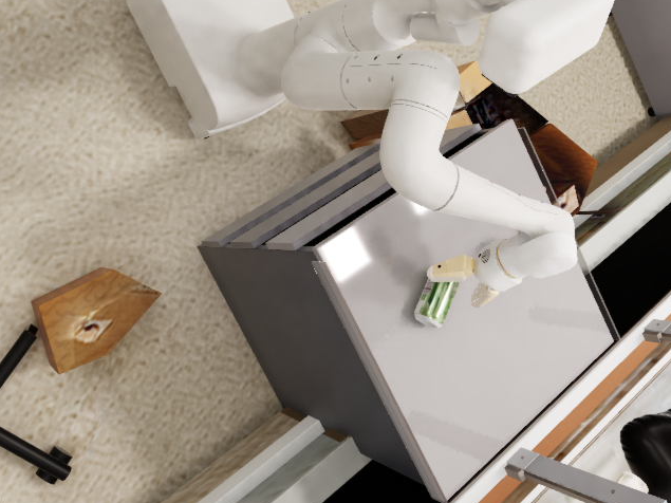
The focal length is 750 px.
* **the brown block at column 88, row 317 real width:** 0.2m
* **estimated depth of the green soda can:** 1.6m
* **the brown block at column 88, row 317 max extent:** 0.3m
